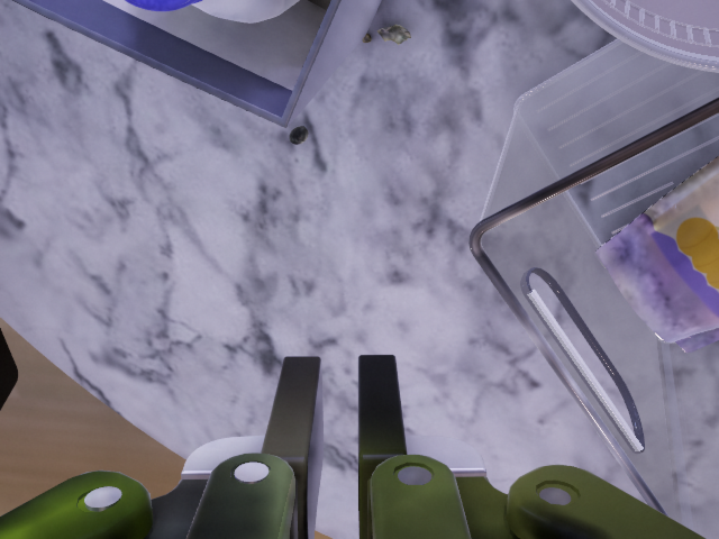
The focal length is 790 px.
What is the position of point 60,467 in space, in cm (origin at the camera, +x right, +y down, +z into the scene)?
(-67.0, 44.4, 175.7)

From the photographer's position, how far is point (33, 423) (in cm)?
170.2

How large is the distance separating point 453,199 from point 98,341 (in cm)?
24.0

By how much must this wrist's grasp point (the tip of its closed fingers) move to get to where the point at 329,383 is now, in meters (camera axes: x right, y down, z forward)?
(-0.013, 0.039, 0.295)

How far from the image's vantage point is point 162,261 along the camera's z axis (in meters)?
0.432

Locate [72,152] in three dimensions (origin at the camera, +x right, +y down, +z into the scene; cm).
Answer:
(-15.0, -6.1, 40.9)

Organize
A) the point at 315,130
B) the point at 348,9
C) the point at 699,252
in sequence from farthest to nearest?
the point at 315,130
the point at 699,252
the point at 348,9

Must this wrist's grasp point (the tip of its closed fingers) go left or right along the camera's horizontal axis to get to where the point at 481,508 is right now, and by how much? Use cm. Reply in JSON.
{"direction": "right", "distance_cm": 2.0}

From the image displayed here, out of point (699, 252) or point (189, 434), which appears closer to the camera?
point (699, 252)

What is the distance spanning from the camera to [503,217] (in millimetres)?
228

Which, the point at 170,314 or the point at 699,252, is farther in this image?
the point at 170,314

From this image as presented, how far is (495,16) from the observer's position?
0.325 m

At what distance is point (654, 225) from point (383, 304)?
142 mm

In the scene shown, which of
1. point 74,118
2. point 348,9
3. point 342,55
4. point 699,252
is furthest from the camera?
point 74,118

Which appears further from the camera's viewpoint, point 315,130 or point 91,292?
point 91,292

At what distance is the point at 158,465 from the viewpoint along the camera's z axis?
1673 millimetres

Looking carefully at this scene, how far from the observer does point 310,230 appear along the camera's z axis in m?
0.399

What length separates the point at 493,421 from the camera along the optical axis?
1.423ft

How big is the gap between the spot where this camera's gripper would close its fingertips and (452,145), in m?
0.226

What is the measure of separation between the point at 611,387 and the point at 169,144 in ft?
0.843

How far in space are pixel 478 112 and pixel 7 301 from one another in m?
0.308

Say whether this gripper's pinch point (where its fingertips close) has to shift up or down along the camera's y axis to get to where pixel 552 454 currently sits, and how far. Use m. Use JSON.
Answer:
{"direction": "down", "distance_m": 0.076}

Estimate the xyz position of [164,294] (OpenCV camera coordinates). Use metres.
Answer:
(-0.110, 0.014, 0.444)

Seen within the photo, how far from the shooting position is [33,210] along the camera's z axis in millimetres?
435

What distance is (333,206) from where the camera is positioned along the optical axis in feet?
1.275

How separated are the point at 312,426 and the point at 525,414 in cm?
32.2

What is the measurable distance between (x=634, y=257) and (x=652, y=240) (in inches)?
0.43
